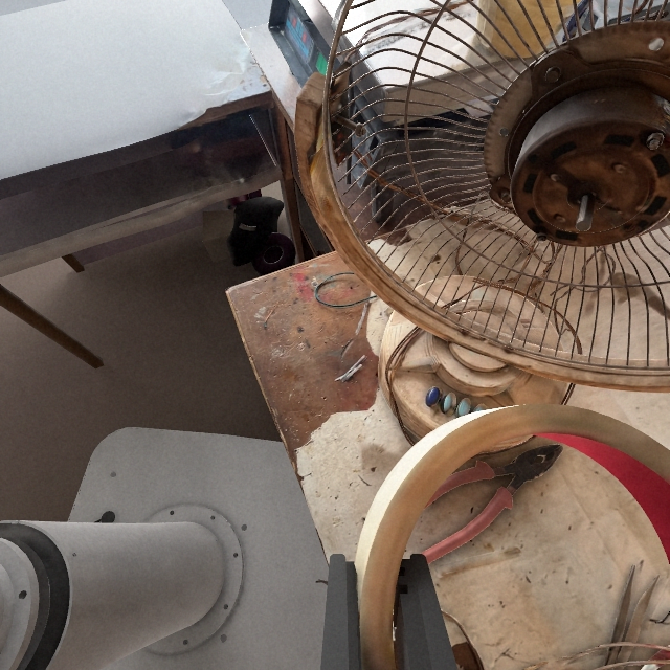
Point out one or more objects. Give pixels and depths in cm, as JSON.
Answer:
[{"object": "red handled pliers", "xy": [526, 471], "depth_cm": 44.2}, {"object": "tweezers", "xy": [619, 631], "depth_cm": 38.8}]

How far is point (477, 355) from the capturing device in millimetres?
436

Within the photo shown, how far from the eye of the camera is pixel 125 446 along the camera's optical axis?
3.011ft

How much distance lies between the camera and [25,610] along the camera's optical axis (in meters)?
0.334

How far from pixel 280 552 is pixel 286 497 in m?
0.102

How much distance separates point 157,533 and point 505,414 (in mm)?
657

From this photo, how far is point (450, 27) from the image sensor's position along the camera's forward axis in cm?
48.2

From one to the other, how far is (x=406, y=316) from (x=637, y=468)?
34.2 cm

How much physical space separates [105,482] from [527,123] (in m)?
0.989

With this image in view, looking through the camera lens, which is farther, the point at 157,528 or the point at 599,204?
the point at 157,528

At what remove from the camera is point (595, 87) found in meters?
0.235

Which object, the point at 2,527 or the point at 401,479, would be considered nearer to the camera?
the point at 401,479

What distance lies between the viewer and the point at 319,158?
1.085 feet

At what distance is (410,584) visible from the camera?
0.089 m

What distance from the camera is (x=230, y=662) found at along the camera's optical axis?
74.4 cm

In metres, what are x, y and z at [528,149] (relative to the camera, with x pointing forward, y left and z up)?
(0.248, -0.117, 0.113)

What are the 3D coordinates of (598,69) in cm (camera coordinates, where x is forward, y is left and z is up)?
(23.0, -14.8, 15.0)

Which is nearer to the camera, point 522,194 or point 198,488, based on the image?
point 522,194
